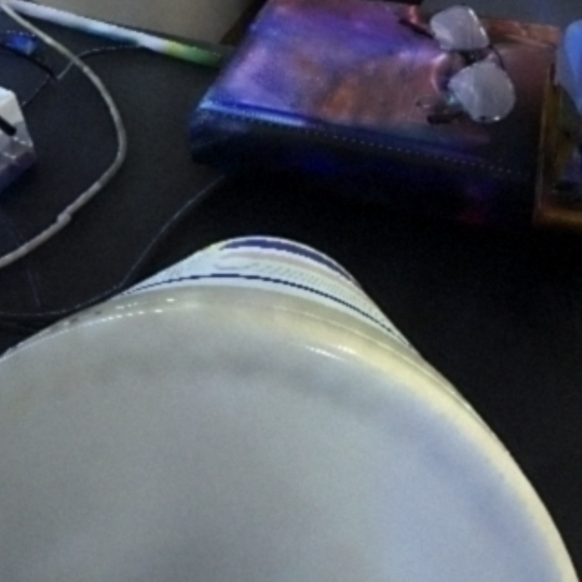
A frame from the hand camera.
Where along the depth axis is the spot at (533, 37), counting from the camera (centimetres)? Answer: 43.6
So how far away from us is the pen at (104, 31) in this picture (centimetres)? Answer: 51.1
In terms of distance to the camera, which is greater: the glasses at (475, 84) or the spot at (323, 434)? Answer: glasses at (475, 84)
